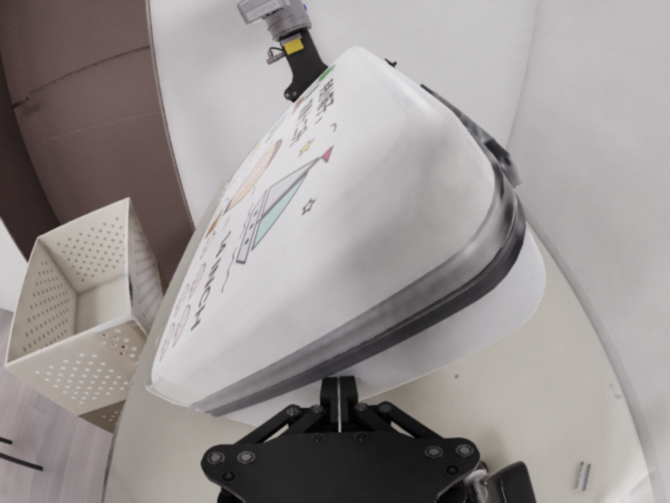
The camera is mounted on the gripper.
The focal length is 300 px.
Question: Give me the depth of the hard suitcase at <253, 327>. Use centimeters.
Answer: Approximately 11.1 cm.

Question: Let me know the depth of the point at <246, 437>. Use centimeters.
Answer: It's about 9.4 cm away.

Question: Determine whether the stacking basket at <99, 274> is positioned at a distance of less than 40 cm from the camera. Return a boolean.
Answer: False

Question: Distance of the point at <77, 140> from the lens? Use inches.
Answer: Roughly 28.5 in from the viewpoint.

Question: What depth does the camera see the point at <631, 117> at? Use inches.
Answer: It's 8.8 in away.

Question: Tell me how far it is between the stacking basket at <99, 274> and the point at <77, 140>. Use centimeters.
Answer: Around 50.6 cm.

